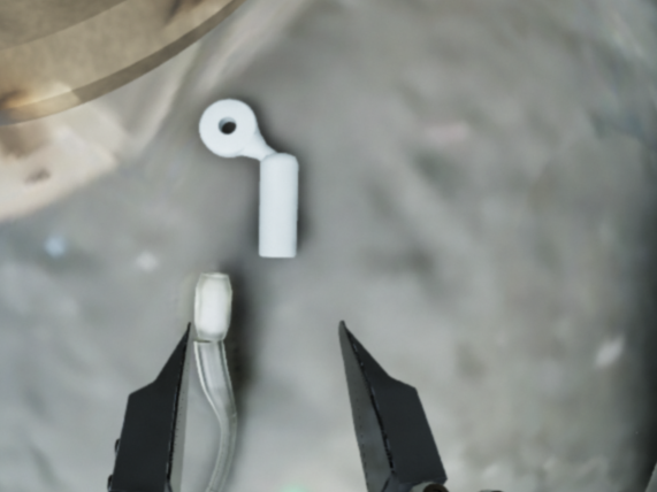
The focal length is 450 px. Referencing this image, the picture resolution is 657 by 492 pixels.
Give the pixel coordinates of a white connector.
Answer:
(279, 207)

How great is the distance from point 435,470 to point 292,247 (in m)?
0.104

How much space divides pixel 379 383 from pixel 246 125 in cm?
11.0

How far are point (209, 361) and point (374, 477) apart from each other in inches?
3.40

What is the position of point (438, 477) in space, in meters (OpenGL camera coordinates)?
(0.025, -0.048, -0.085)

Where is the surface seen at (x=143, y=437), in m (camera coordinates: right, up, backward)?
(-0.037, -0.041, -0.083)

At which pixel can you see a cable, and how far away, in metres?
(214,375), 0.162 metres

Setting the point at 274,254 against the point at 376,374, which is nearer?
the point at 376,374

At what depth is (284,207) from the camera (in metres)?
0.168

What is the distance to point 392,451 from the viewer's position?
9.0 centimetres

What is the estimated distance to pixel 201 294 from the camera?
15.9 cm

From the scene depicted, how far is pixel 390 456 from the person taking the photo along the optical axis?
9.0 centimetres

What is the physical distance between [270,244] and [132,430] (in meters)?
0.095

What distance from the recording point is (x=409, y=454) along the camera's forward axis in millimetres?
89

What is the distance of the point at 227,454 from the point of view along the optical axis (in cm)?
17.2

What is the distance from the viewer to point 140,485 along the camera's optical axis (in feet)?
0.241

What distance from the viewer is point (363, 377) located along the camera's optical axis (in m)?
0.111

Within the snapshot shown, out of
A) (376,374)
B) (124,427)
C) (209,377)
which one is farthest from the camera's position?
(209,377)
